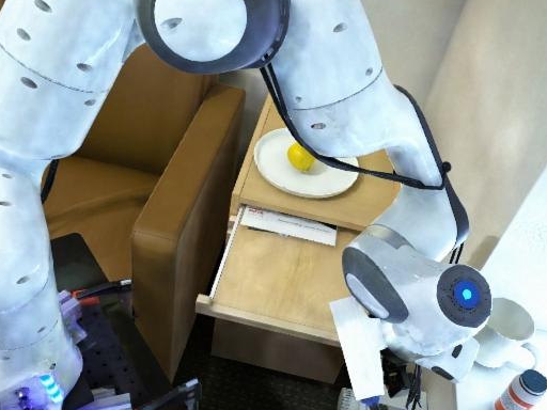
Distance of the surface at [260, 200] from the lens?
A: 1.28 m
B: 0.70 m
A
Any idea how far the surface at [292, 105] is from the surface at [185, 299]?
A: 0.55 m
B: 1.06 m
B
I'm trying to figure out how much farther back the surface at [185, 299] is than the surface at [318, 254]. Any idea?
A: 0.07 m
B: 0.26 m
C: 0.04 m
D: 0.14 m
B
Estimate depth: the surface at [69, 277].
A: 1.74 m
B: 2.92 m
C: 4.90 m
D: 1.04 m
D
Can you tell me which is farther away, the surface at [270, 371] or the surface at [292, 105]?
A: the surface at [270, 371]
B: the surface at [292, 105]
A
I'd like the distance from the camera to the surface at [218, 123].
A: 1.54 m
B: 5.67 m
C: 2.38 m
D: 3.68 m
A
Roughly how far is the surface at [218, 123] from the surface at [270, 371] in the actual scene?
A: 0.80 m
B: 1.58 m
A
I'd like to know the distance between the surface at [318, 254] and the surface at [260, 200].
A: 0.33 m
B: 0.18 m
C: 0.10 m
D: 0.06 m
B
